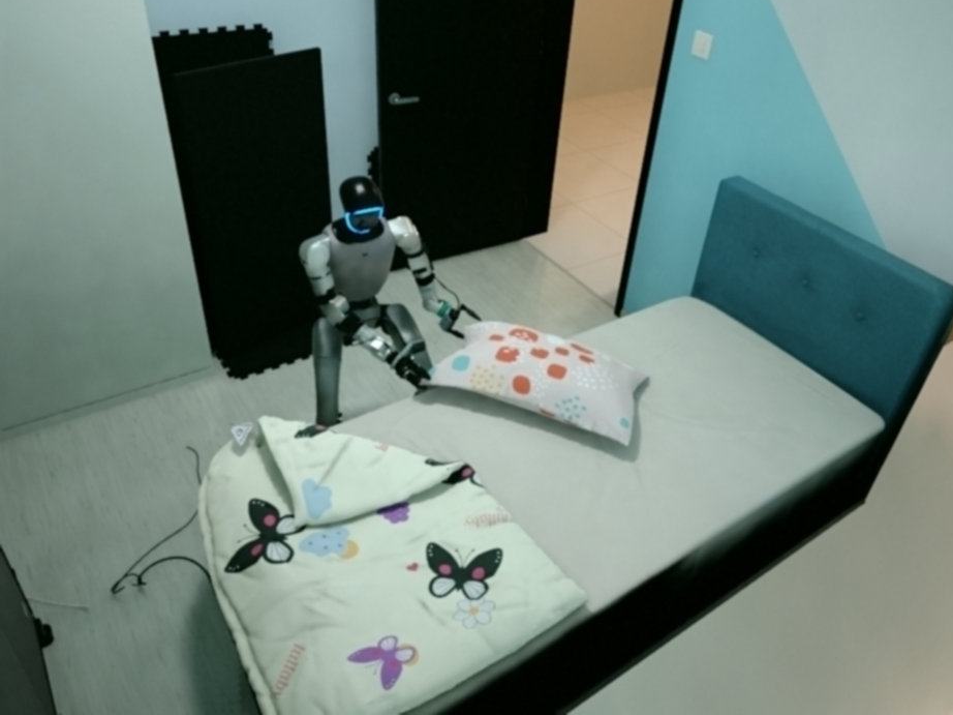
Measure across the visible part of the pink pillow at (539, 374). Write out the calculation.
True span ≈ 56.5 cm
Edges: (457, 351), (633, 402)
Span in pixels = √((633 - 457)² + (402 - 351)²) = 183 px
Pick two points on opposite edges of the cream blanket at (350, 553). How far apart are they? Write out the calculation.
True span ≈ 69.3 cm
Edges: (220, 606), (491, 497)
Span in pixels = √((491 - 220)² + (606 - 497)²) = 292 px
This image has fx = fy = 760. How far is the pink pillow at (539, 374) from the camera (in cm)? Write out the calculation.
Distance = focal length × true span / span in pixels = 760 × 56.5 / 183 = 234.6 cm
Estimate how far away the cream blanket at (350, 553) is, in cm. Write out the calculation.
Distance = focal length × true span / span in pixels = 760 × 69.3 / 292 = 180.4 cm
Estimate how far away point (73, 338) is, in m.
2.64
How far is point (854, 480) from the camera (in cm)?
261.2
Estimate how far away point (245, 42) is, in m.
2.93
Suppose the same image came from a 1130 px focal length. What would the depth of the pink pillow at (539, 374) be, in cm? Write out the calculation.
Distance = focal length × true span / span in pixels = 1130 × 56.5 / 183 = 348.9 cm
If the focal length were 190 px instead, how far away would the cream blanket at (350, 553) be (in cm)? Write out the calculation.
Distance = focal length × true span / span in pixels = 190 × 69.3 / 292 = 45.1 cm
